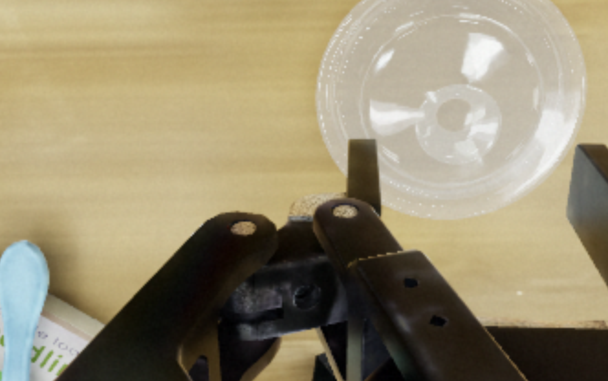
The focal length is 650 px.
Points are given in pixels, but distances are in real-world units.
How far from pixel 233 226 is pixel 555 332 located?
0.057 m

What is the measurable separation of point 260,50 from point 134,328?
5.99 inches

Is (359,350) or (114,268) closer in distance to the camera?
(359,350)

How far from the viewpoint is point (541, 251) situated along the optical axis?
258 millimetres

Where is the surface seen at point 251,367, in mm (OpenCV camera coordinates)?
(-9, 31, 120)

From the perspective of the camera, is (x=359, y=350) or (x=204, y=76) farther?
(x=204, y=76)

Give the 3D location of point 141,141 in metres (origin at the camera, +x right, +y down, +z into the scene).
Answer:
(-0.061, -0.019, 0.251)

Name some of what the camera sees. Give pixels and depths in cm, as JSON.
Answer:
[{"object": "light blue spoon", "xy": [19, 314], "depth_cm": 27.4}, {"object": "small clear lid", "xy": [473, 141], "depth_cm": 20.2}]

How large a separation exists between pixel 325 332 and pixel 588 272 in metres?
0.174

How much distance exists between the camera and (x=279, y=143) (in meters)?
0.246

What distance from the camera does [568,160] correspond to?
9.38 inches

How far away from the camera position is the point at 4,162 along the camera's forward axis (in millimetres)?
260

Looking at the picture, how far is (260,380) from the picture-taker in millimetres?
301

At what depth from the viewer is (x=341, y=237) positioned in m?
0.113

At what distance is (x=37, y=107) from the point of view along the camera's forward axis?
0.248 m

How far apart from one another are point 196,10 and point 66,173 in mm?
86

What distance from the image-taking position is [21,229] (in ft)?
0.900
